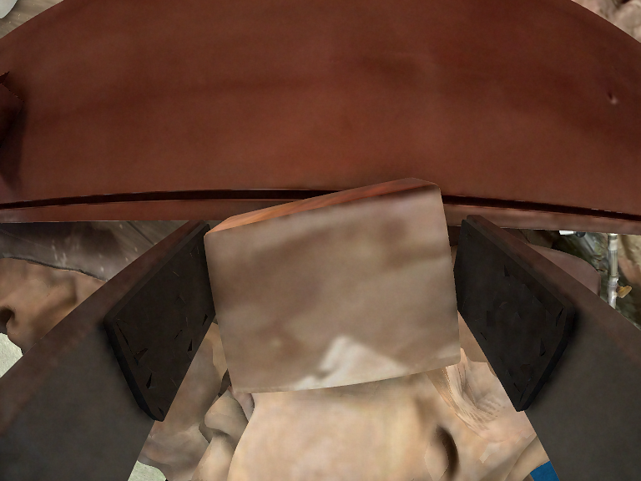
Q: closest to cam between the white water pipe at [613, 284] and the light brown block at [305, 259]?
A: light brown block
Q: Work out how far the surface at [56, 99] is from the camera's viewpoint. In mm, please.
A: 94
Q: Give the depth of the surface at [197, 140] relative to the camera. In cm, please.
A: 9.9
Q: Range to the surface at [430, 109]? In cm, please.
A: 9.6
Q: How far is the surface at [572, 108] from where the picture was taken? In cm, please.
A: 9.3
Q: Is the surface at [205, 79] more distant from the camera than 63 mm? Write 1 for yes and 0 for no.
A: 1
